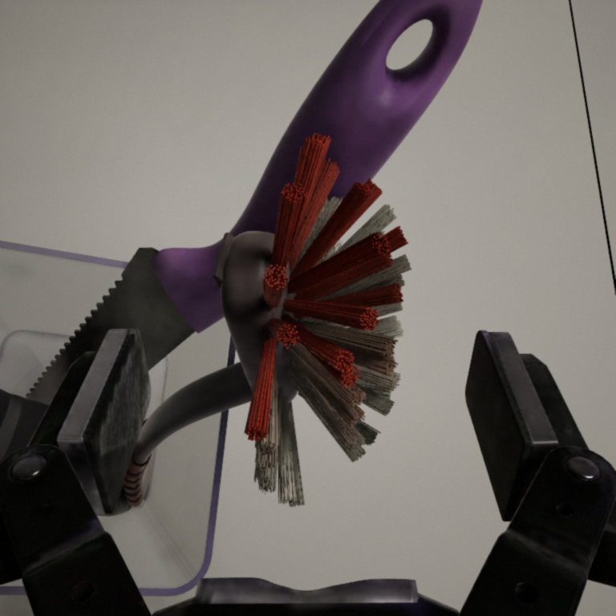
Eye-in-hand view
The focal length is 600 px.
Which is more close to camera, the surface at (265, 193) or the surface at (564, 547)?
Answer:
The surface at (564, 547) is in front.
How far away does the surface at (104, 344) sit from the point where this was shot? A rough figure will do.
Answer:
Roughly 13 centimeters.
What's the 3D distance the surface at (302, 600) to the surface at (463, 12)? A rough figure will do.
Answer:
~12 centimeters
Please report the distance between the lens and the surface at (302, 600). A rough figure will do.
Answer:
It's 8 centimeters away.
